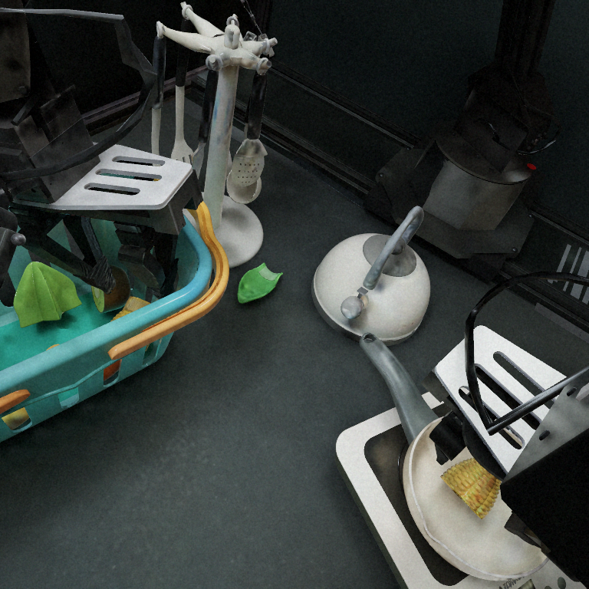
The distance from the camera to the cream kettle at (x=380, y=313) exceeds that to the spot at (x=53, y=113) by 20.5 centimetres.
Seen from the camera, the perforated toy utensil at (x=250, y=162) lies at a depth of 45.1 centimetres.
Relative to the camera, the kitchen utensil at (x=211, y=87) sits at a depth of 37.6 centimetres.
The 3D distance between the kitchen utensil at (x=211, y=87) and the cream kettle at (x=380, y=313) comes to 25.1 centimetres.
From where the picture was taken, the spot at (x=3, y=491) is about 33.2 centimetres away.
From the viewpoint of this photo, the spot at (x=61, y=544) is 32.0 centimetres away.
